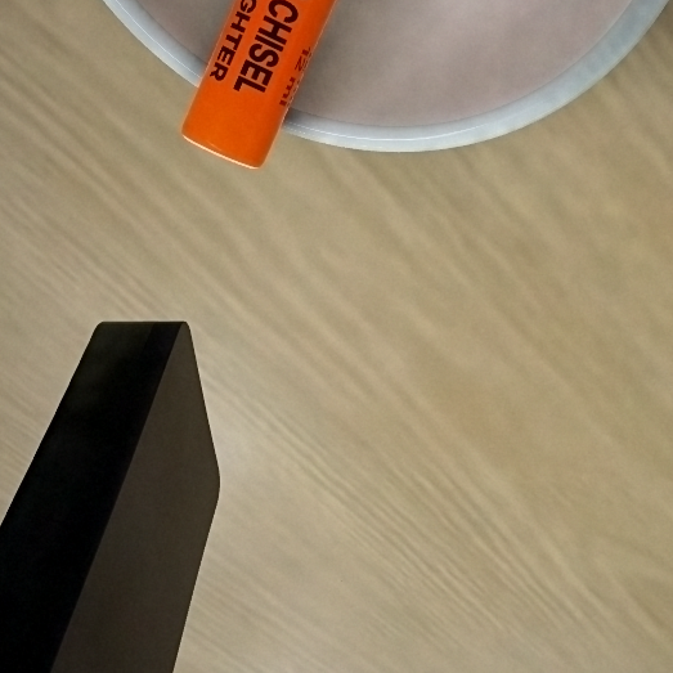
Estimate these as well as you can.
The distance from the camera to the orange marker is 21.3 cm.
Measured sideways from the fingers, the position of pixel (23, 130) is 13.6 cm left.
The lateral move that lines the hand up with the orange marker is 4.3 cm left.
